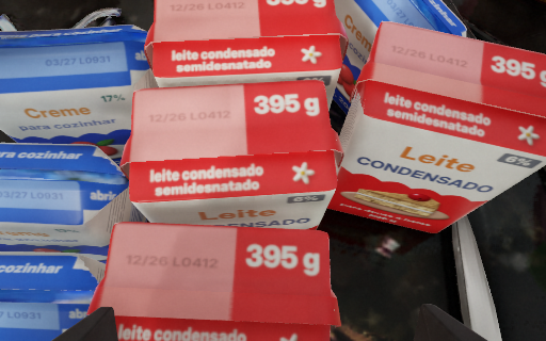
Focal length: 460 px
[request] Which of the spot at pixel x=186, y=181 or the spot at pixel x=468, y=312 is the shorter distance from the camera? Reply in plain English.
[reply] Looking at the spot at pixel x=186, y=181 and the spot at pixel x=468, y=312, the camera sits closer to the spot at pixel x=186, y=181.
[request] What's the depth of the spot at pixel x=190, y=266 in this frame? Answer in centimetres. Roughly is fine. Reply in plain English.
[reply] The spot at pixel x=190, y=266 lies at roughly 14 cm from the camera.
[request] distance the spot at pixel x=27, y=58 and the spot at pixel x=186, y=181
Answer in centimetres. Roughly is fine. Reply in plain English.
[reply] As the crow flies, the spot at pixel x=27, y=58 to the spot at pixel x=186, y=181 is 9 cm.
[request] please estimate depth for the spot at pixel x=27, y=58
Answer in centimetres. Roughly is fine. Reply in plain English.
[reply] The camera sees the spot at pixel x=27, y=58 at a depth of 18 cm.
